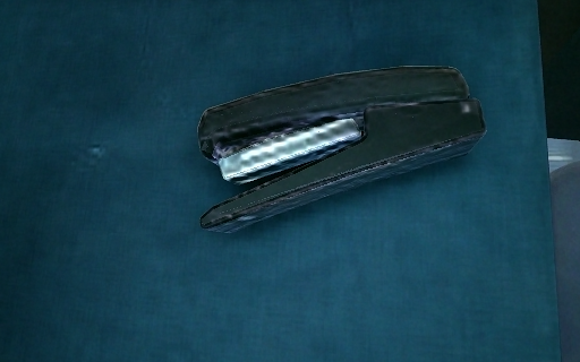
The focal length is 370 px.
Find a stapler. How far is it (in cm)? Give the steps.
Position in the image: (315, 126)
Opposite edges: (221, 170), (468, 88)
Apparent size = sqrt((468 - 221)^2 + (170 - 88)^2) = 260 px
Real size ≈ 10.7 cm
Distance = focal length * real size / apparent size = 370 * 10.7 / 260 = 15.2 cm
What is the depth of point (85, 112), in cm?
22.0
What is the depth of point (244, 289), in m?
0.175
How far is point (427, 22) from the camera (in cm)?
18.0
